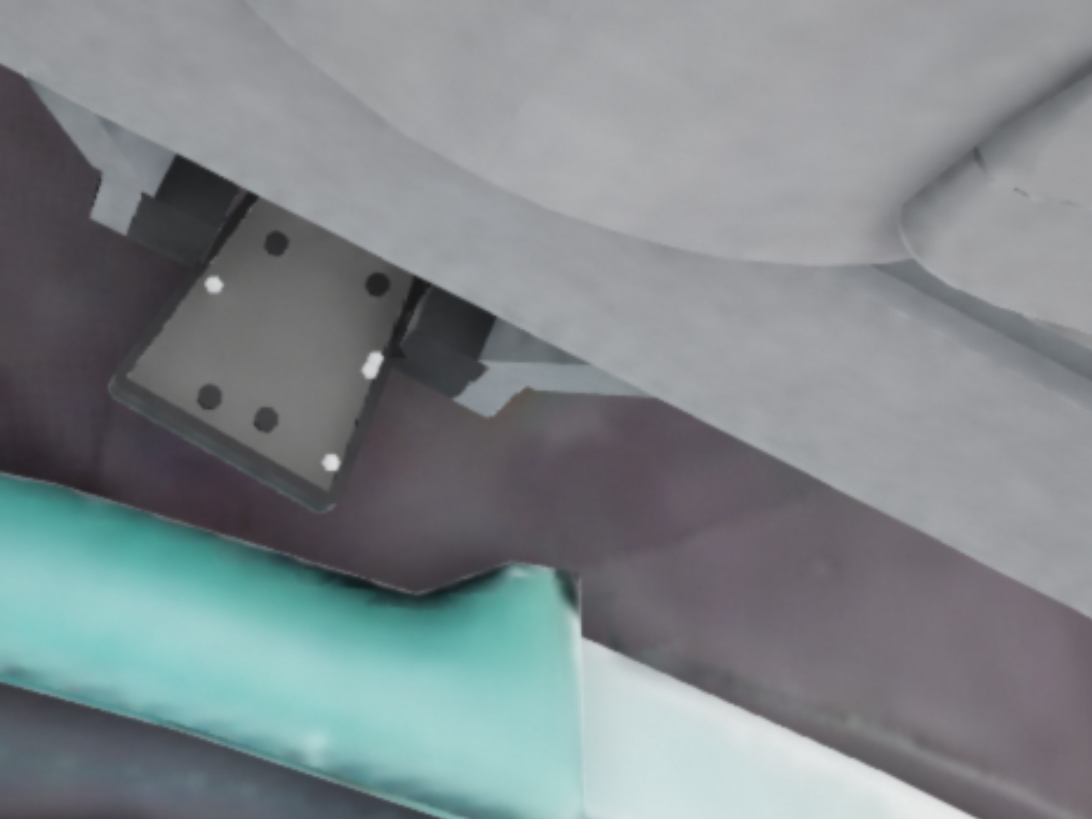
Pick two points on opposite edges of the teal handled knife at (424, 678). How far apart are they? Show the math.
Actual span ~ 2.8 cm
Edges: (395, 802), (448, 581)
Span in pixels = sqrt((448 - 395)**2 + (802 - 581)**2) = 227 px
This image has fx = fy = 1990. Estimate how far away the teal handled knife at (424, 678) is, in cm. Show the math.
Depth = focal length * actual span / span in pixels = 1990 * 2.8 / 227 = 24.5 cm
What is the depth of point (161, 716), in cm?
23.6
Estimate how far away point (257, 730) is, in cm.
23.6
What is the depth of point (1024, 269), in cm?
10.9
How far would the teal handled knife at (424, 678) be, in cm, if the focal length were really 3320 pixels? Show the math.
Depth = focal length * actual span / span in pixels = 3320 * 2.8 / 227 = 41.0 cm
